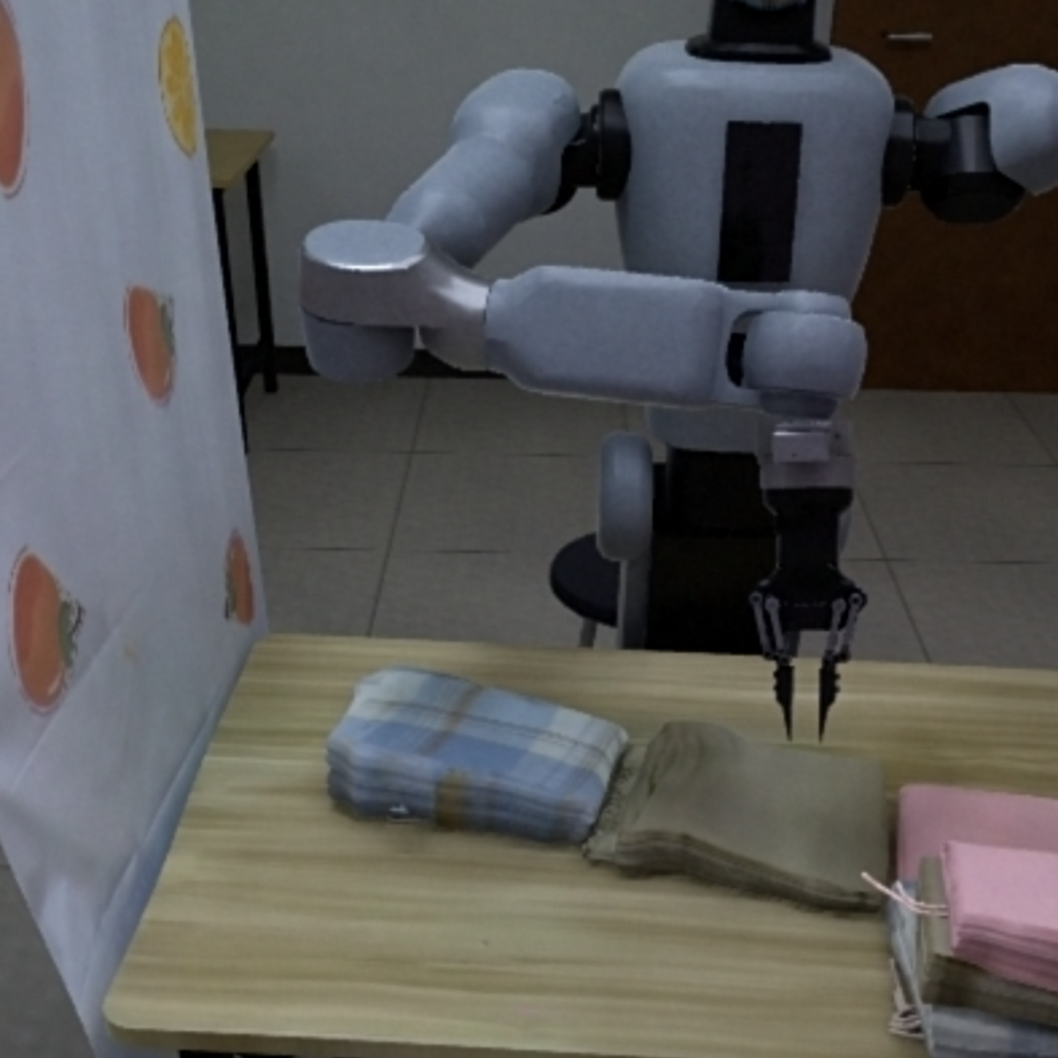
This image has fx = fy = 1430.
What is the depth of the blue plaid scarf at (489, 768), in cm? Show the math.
True size ≈ 25.6 cm
Edge pixels: (335, 726), (603, 799)
Apparent size = √((603 − 335)² + (799 − 726)²) = 278 px
Depth = focal length × true size ÷ apparent size = 1430 × 25.6 ÷ 278 = 131.7 cm
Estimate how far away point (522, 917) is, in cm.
120.4
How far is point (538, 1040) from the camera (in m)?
1.085
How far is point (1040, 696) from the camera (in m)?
1.524
